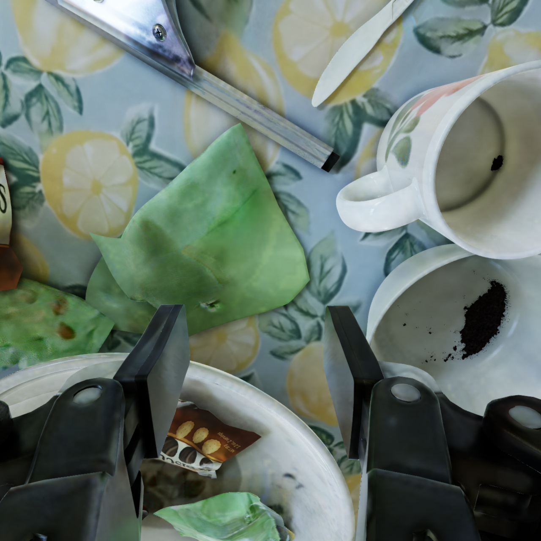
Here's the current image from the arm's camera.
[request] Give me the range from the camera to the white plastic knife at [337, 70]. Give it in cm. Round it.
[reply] Somewhere near 23 cm.
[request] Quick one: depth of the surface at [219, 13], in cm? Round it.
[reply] Close to 22 cm.
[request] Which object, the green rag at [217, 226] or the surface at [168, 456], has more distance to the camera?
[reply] The surface at [168, 456] is farther.
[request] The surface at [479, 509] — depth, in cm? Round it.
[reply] 6 cm from the camera.
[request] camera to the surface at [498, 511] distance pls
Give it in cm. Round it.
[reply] Close to 6 cm.
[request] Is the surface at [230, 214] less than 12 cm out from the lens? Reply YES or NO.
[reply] NO
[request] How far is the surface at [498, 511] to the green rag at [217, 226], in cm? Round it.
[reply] Around 21 cm, point to point.
